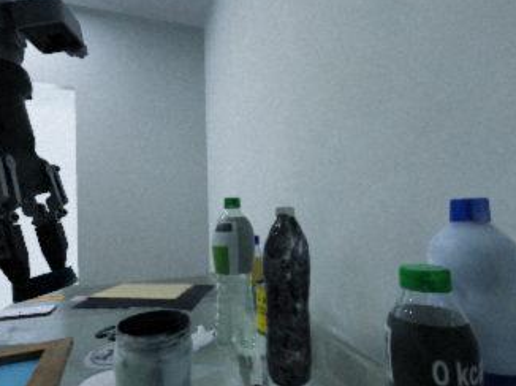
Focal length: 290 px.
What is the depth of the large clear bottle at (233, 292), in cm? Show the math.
Actual size ≈ 26.7 cm
Opposite edges: (232, 209), (234, 354)
Size in the image = √((234 − 232)² + (354 − 209)²) = 145 px
Depth = focal length × actual size ÷ size in the image = 290 × 26.7 ÷ 145 = 53.4 cm
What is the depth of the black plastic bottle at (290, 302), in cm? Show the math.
Actual size ≈ 6.3 cm
Opposite edges: (266, 303), (308, 302)
Size in the image = √((308 − 266)² + (303 − 302)²) = 42 px
Depth = focal length × actual size ÷ size in the image = 290 × 6.3 ÷ 42 = 43.5 cm
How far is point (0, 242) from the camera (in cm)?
22.4
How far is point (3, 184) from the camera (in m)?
0.22
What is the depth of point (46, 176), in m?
0.28
